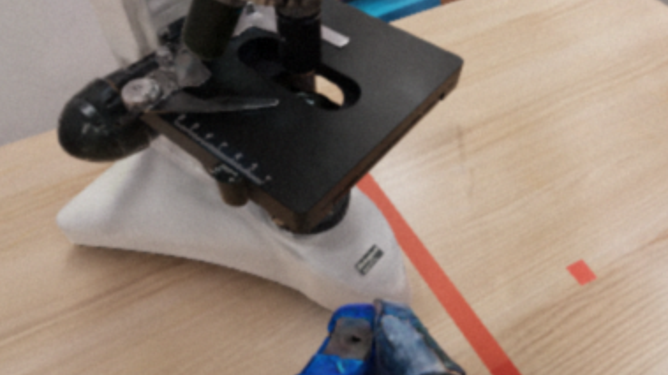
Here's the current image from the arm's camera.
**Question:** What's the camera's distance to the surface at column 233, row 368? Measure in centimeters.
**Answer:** 32.6 cm.

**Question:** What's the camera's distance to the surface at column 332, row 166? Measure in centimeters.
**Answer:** 20.4 cm.

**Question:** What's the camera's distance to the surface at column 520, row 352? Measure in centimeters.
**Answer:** 33.3 cm.

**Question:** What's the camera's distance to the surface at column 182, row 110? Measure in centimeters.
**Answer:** 22.4 cm.

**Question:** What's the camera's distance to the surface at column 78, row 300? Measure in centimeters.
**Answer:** 35.9 cm.

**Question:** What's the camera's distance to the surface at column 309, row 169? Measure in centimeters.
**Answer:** 20.3 cm.

